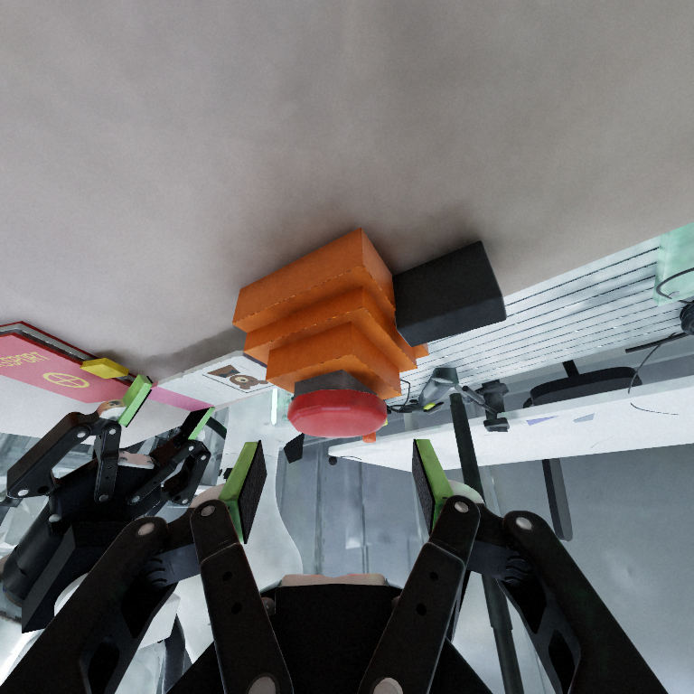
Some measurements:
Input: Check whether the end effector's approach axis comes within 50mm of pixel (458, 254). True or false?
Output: False
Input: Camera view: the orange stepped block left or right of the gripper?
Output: Right
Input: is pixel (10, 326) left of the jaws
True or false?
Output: True
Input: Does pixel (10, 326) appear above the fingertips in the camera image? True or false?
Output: True
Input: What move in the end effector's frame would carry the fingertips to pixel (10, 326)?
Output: Left by 249mm / up by 45mm / forward by 79mm
